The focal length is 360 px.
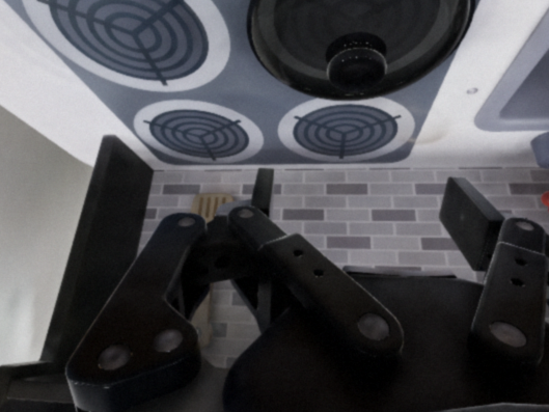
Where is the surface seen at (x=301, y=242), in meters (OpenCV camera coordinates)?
(0.007, 0.009, 0.096)

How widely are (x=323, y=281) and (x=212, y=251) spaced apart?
4.3 cm

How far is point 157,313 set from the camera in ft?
0.267

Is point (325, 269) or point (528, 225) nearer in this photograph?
point (325, 269)

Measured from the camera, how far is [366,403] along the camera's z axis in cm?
6.7

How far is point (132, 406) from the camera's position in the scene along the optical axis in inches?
2.83

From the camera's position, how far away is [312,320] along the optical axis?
83 mm

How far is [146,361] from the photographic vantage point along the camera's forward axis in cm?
7.1

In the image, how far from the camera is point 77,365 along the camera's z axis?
0.070 m

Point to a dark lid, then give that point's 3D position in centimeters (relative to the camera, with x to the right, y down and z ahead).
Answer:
(364,2), at (4.1, -9.3, 15.8)

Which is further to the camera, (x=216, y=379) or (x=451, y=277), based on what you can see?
(x=451, y=277)

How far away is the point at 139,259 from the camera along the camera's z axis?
96mm

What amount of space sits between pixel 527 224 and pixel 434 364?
0.230 ft

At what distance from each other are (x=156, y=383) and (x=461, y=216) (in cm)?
12.4

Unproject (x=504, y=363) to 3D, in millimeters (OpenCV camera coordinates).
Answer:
(43, 29, 70)

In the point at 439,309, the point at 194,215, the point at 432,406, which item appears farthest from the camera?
the point at 194,215

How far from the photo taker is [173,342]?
0.075m

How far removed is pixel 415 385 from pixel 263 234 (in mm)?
53
